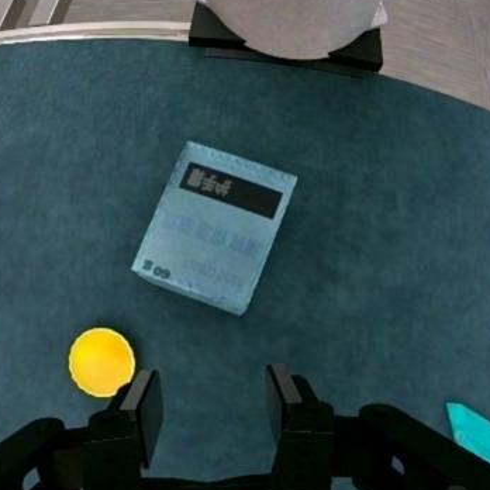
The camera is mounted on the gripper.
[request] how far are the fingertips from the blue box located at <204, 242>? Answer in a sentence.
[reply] Measured from the fingertips, the blue box located at <204, 242> is 10.1 cm away.
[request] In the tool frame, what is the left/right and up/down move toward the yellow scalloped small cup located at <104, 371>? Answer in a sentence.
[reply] The in-plane displacement from the gripper axis to the yellow scalloped small cup located at <104, 371> amounts to 8.1 cm left and 4.2 cm down.
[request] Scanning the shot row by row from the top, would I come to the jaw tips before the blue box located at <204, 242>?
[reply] No.
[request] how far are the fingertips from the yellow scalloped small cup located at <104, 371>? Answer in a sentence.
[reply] Measured from the fingertips, the yellow scalloped small cup located at <104, 371> is 15.9 cm away.
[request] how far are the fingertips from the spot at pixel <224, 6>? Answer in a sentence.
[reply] Measured from the fingertips, the spot at pixel <224, 6> is 30.8 cm away.
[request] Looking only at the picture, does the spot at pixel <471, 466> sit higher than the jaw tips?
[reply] No.
